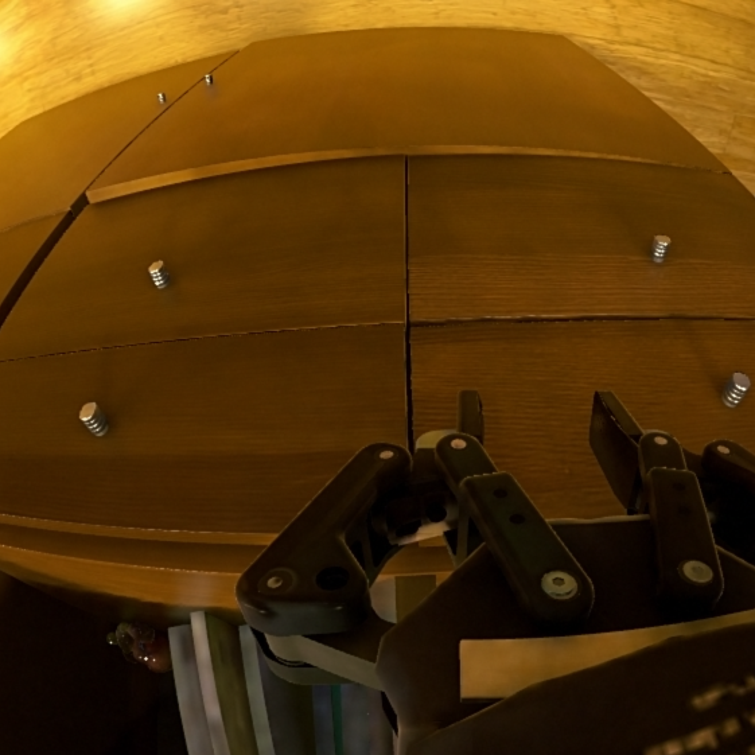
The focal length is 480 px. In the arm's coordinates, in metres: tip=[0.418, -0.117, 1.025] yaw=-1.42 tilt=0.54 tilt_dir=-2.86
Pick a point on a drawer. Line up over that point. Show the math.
Drawer: at (190, 256)
Going straight down, the gripper lands at: (427, 9)
Gap right in the image ≈ -0.209 m
Gap up in the image ≈ -0.045 m
Image right, in the arm's axes = (cos(yaw), sin(yaw)) = (cos(-1.42), sin(-1.42)) = (0.150, -0.989)
Image up, in the arm's axes = (-sin(yaw), cos(yaw)) = (0.989, 0.150)
Move = gap right × image right + gap up × image up = -0.209 × (0.150, -0.989) + (-0.045) × (0.989, 0.150) = (-0.076, 0.200) m
New position = tip + move = (0.418, -0.117) + (-0.076, 0.200) = (0.342, 0.083) m
Distance to move = √((-0.076)² + 0.200²) = 0.214 m
Lined up before moving (within 0.02 m)? 0.214 ≥ 0.02, so no
